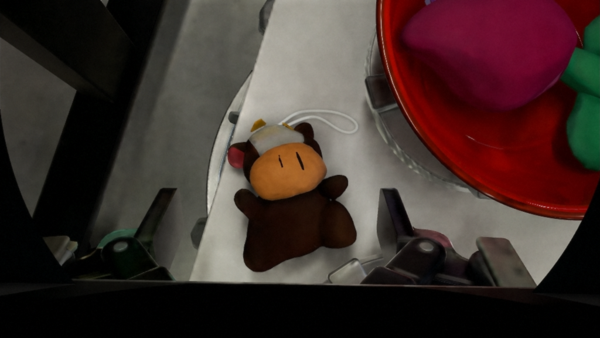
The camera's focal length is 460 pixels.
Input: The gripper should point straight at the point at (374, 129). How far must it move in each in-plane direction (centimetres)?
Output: Translate 5.0 centimetres to the right and 0.4 centimetres up.
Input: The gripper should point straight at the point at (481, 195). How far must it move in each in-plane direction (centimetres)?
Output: Translate 9.9 centimetres to the right and 1.7 centimetres down.
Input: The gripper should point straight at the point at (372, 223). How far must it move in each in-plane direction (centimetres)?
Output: Translate 4.8 centimetres to the right and 4.0 centimetres down.
